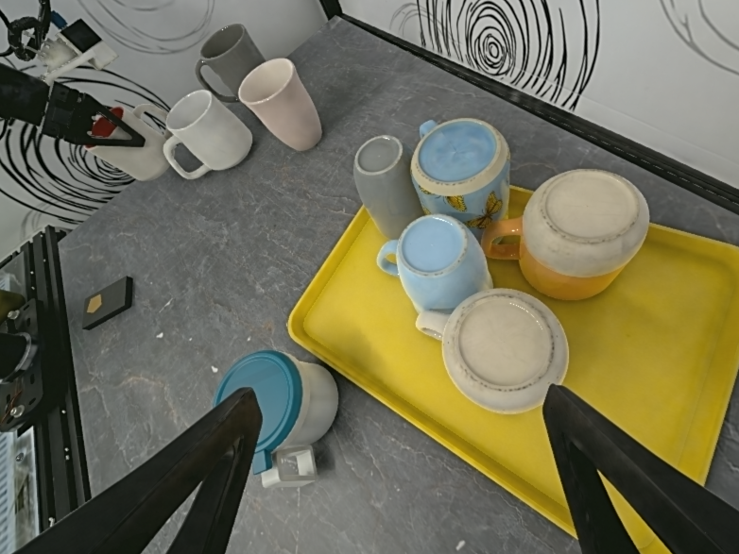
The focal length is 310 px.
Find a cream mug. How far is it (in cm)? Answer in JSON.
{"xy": [493, 327], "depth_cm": 22.0}
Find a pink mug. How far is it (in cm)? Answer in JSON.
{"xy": [279, 107], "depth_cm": 41.7}
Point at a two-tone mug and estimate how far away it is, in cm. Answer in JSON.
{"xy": [556, 231], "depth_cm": 23.2}
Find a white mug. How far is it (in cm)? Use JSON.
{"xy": [210, 141], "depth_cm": 48.1}
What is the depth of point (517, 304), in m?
0.220
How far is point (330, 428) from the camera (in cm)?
31.9
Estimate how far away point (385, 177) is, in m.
0.296
